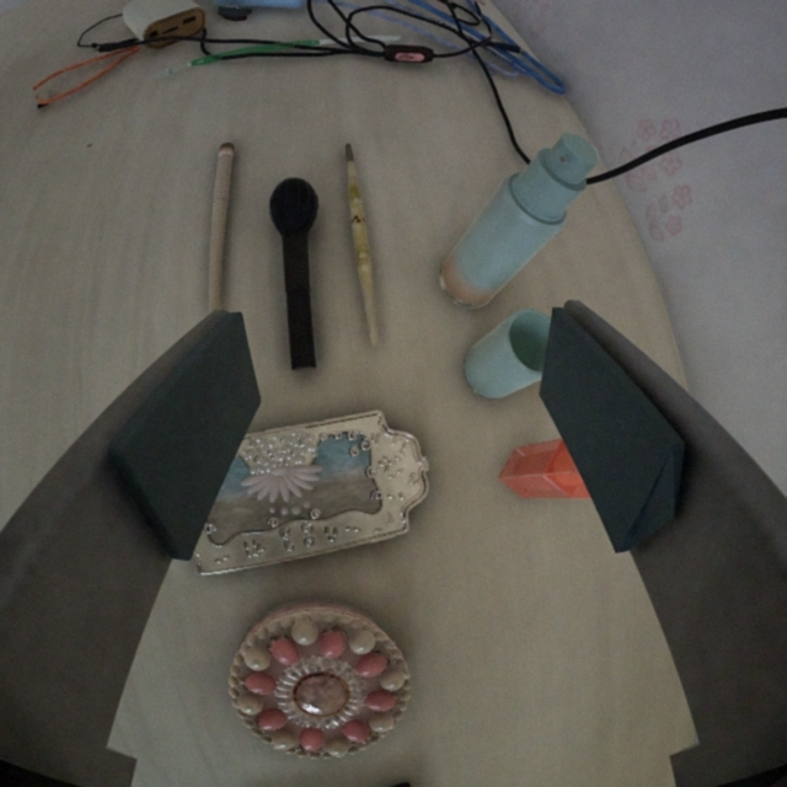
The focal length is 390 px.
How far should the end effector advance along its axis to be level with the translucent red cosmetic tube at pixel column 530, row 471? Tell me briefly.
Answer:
Still 0.055 m.
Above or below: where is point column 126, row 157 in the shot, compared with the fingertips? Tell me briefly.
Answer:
In the shot, point column 126, row 157 is above the fingertips.
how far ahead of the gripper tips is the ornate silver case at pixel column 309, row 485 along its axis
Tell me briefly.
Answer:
I'd say 0.045 m.
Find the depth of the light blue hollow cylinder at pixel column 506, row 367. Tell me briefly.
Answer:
Around 0.169 m.
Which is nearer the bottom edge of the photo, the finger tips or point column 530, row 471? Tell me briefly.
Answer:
Point column 530, row 471 is closer to the bottom edge than the finger tips.
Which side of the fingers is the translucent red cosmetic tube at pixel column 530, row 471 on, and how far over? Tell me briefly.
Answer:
For the translucent red cosmetic tube at pixel column 530, row 471: 0.062 m right.
